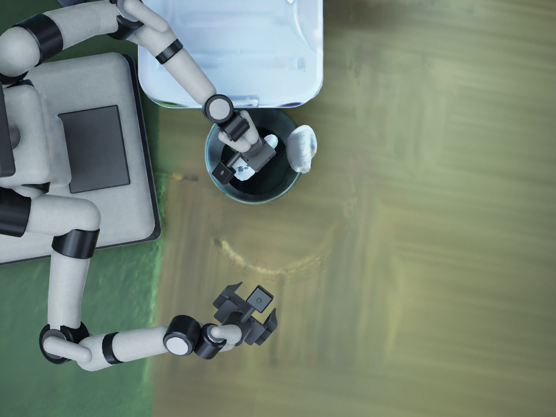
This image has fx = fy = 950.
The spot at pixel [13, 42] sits 178 cm from the camera.
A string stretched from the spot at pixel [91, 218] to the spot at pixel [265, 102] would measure 53 cm.
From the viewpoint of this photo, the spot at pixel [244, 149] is 215 cm away.
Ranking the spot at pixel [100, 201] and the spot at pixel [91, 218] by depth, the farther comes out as the spot at pixel [100, 201].
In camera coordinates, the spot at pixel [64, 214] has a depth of 191 cm.
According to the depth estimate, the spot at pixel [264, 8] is 222 cm from the camera.
